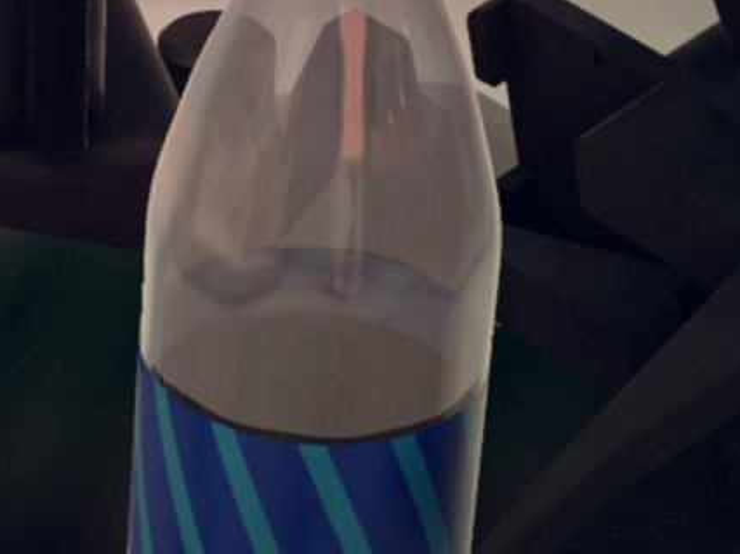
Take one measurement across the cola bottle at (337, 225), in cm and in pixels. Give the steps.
Physical span ~ 6.2 cm
Endpoints: (147, 213), (500, 236)
Span in pixels = sqrt((500 - 147)**2 + (236 - 213)**2) = 354 px
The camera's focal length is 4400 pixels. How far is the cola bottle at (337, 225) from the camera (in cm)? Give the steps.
Depth = focal length * physical span / span in pixels = 4400 * 6.2 / 354 = 77.1 cm
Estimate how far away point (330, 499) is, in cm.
77.8
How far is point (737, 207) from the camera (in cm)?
79.5
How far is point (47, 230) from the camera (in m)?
1.304
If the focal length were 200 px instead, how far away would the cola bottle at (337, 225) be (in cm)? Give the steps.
Depth = focal length * physical span / span in pixels = 200 * 6.2 / 354 = 3.5 cm
